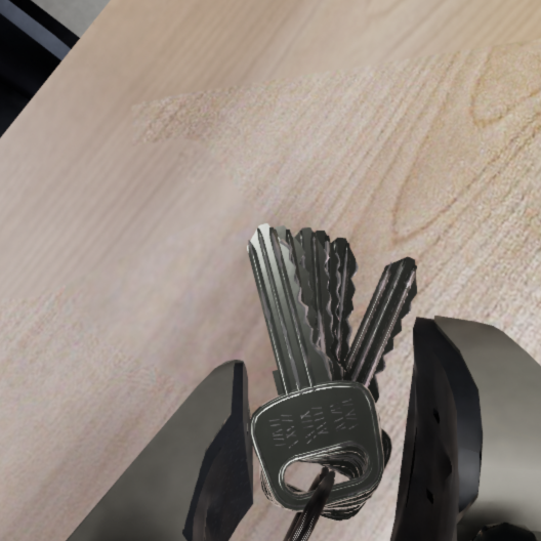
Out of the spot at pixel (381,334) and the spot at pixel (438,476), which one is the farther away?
the spot at pixel (381,334)

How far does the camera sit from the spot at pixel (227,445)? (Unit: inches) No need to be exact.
around 4 inches

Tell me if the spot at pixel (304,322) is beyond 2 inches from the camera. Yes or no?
yes

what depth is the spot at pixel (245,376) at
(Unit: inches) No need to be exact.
around 5 inches

